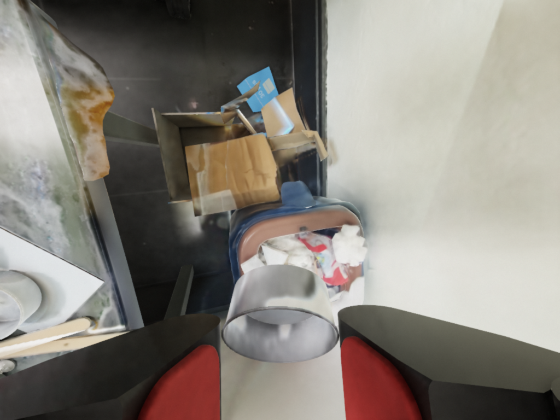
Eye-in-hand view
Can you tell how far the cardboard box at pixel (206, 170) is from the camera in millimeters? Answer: 404 mm
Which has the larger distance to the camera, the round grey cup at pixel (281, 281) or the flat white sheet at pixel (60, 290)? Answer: the flat white sheet
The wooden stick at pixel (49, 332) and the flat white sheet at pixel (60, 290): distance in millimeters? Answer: 32 mm
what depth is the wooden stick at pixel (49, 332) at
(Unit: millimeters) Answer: 158 mm
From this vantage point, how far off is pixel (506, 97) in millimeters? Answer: 203 mm
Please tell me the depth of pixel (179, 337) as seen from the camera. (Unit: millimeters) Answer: 66 mm
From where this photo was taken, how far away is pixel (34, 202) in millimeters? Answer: 141 mm
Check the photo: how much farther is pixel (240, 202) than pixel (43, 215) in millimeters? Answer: 282 mm
